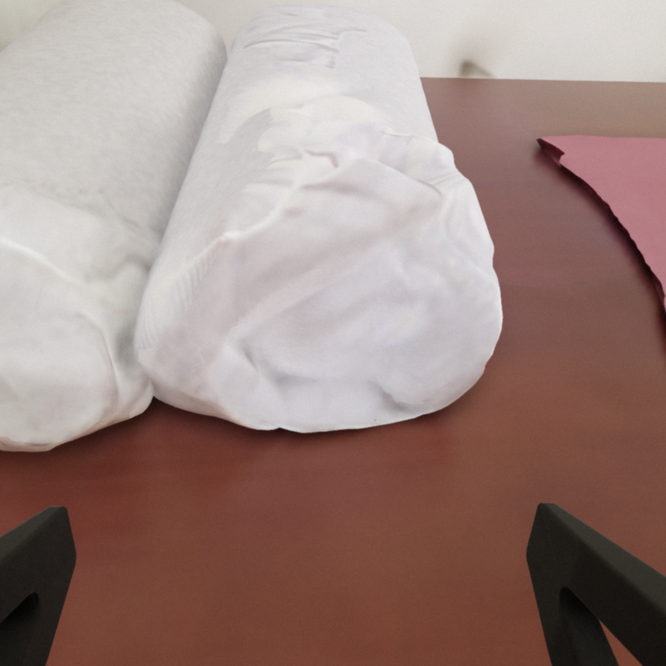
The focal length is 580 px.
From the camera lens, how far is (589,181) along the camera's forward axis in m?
0.391

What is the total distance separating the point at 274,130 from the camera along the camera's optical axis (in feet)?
0.666

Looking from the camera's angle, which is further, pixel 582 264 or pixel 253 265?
pixel 582 264

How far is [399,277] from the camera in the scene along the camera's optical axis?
185mm

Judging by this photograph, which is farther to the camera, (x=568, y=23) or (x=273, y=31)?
(x=568, y=23)

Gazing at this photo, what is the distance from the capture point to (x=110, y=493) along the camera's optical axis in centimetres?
20.8

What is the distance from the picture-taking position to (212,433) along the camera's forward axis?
0.230m

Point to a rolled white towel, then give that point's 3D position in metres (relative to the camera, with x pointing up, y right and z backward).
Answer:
(280, 226), at (0.030, -0.015, -0.161)

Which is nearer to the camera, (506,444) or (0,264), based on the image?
(0,264)

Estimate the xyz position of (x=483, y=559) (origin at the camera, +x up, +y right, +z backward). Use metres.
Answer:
(-0.078, 0.052, -0.198)

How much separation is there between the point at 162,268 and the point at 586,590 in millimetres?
149

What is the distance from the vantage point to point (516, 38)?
542 millimetres

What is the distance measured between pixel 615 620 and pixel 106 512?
0.171 metres

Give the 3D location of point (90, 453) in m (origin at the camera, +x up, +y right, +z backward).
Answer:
(-0.046, -0.093, -0.220)

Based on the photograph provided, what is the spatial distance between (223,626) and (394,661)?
2.08 inches

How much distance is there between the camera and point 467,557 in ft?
0.651

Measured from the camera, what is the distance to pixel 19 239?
0.550 ft

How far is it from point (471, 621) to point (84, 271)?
0.543 ft
